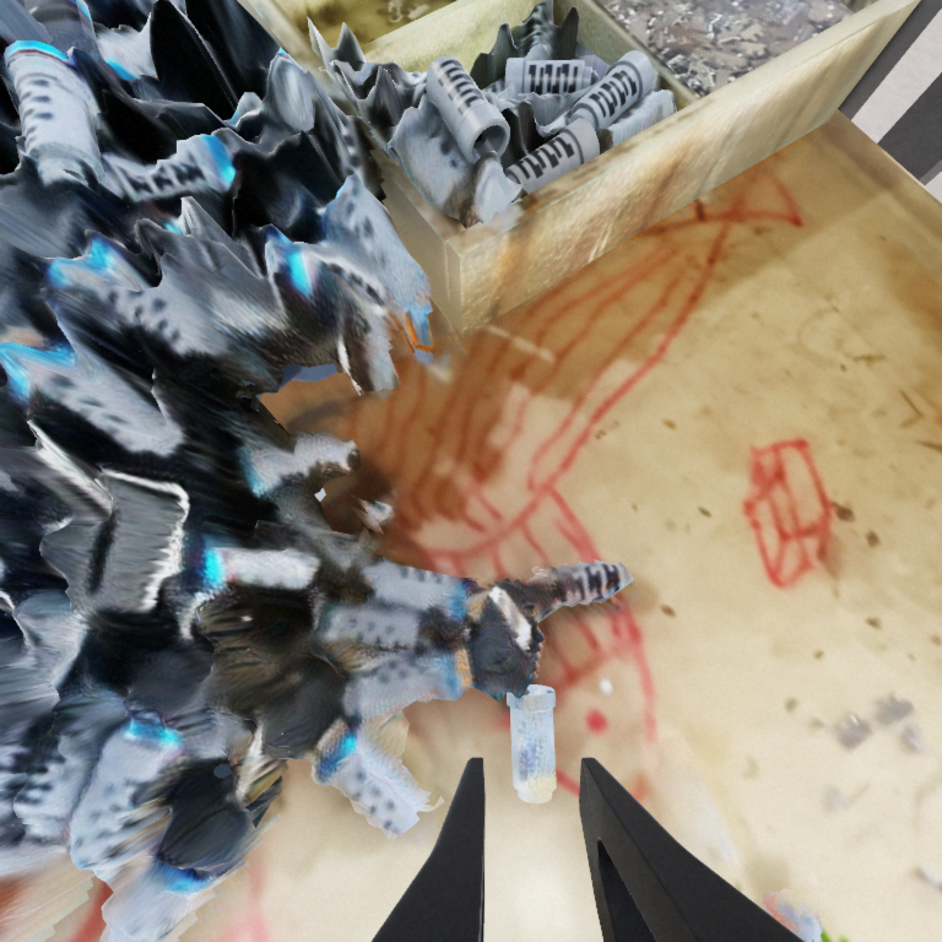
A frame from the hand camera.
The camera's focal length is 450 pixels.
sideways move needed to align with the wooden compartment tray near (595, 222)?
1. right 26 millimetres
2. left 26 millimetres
1.

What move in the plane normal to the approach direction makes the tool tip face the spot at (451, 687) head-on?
left 19 millimetres; up 11 millimetres

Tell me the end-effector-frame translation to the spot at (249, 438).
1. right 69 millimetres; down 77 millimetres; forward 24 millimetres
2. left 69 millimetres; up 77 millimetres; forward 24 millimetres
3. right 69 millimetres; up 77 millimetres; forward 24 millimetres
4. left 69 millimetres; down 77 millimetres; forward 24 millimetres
2.

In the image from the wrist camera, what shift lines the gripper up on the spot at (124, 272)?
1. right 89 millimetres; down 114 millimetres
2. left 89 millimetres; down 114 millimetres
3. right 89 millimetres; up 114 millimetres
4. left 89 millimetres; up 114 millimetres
4.

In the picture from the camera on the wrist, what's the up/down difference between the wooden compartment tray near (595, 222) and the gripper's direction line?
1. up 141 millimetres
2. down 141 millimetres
1.

